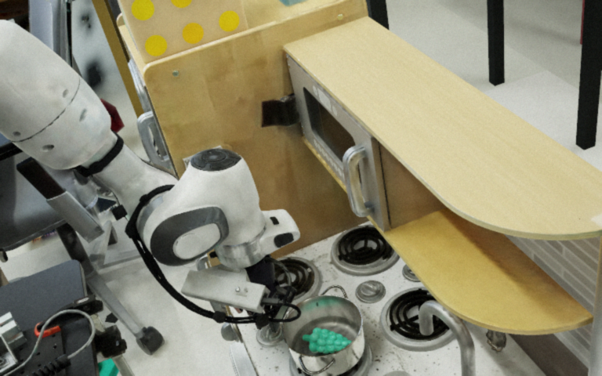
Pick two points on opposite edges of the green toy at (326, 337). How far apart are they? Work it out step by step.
Physical span ≈ 3.8 cm
Endpoints: (326, 353), (327, 329)
Span in pixels = √((327 − 326)² + (353 − 329)²) = 24 px
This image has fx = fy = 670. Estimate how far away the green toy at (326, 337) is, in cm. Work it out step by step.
Depth = focal length × physical span ÷ span in pixels = 670 × 3.8 ÷ 24 = 106.1 cm
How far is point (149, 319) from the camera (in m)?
2.058
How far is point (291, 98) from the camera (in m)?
1.141
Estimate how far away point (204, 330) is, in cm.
197.7
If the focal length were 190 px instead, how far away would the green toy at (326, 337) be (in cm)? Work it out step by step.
Depth = focal length × physical span ÷ span in pixels = 190 × 3.8 ÷ 24 = 30.1 cm
